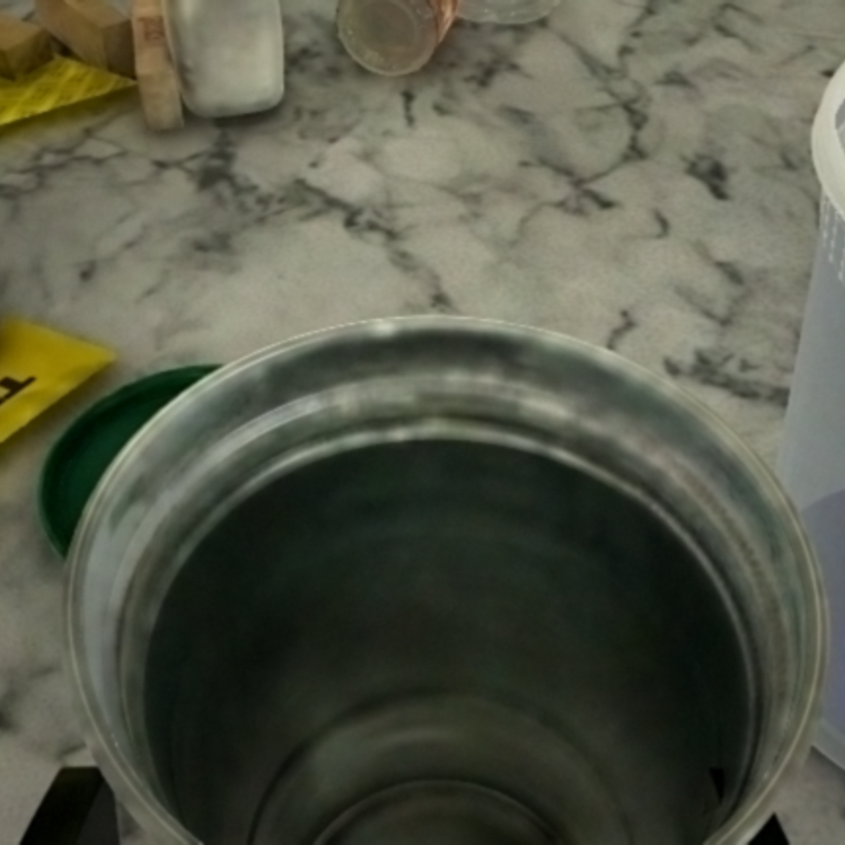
Q1. Along the gripper frame's vertical axis, how far is the yellow packet at (51, 85) from where the gripper points? No need to be exact.
A1. 4 inches up

Q2. Point (802, 261) closer than 4 inches to the fingertips? Answer yes or no.
A2. No

Q3. From the wrist camera view, is the yellow packet at (51, 85) on the gripper's left side? Answer yes or no.
A3. Yes

Q4. What is the distance between the camera and the yellow packet at (51, 85)? No need to be exact.
A4. 19 inches

